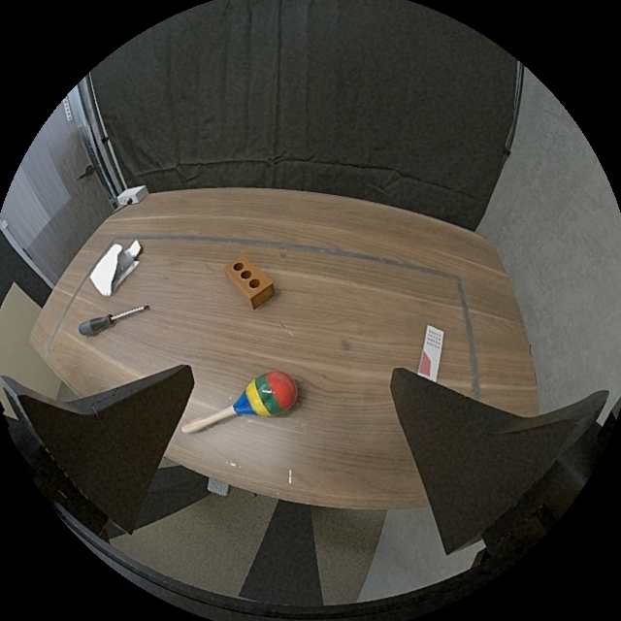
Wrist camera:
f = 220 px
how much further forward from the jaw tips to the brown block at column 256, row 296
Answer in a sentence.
The fingertips would draw level with the brown block after a forward move of 29.1cm.
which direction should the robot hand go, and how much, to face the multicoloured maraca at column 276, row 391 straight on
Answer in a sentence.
Aiming the tool tip at the multicoloured maraca without moving forward requires 3.4cm left and 11.7cm down.
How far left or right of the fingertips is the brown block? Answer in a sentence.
The side offset from the fingertips to the brown block works out to 8.3cm left.
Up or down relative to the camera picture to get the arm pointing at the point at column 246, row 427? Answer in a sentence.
In image space, the end effector points at the point at column 246, row 427 after moving down.
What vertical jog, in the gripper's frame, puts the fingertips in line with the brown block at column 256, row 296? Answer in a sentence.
The up/down move of the end effector in its own frame that lines it up with the brown block at column 256, row 296 is 2.3cm down.
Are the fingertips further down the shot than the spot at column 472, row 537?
No.
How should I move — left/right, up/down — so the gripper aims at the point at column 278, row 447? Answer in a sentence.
Aiming the tool tip at the point at column 278, row 447 without moving forward requires 3.6cm left and 21.3cm down.
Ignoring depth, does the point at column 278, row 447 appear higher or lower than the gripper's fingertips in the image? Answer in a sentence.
The point at column 278, row 447 is lower in the image.
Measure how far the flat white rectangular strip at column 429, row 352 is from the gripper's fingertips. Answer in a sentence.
The distance separating the flat white rectangular strip from the fingertips is 35.3cm.
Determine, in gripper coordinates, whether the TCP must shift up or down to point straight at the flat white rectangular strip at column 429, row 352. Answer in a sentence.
To aim directly at the flat white rectangular strip at column 429, row 352, the end effector must shift, in its own frame, down.
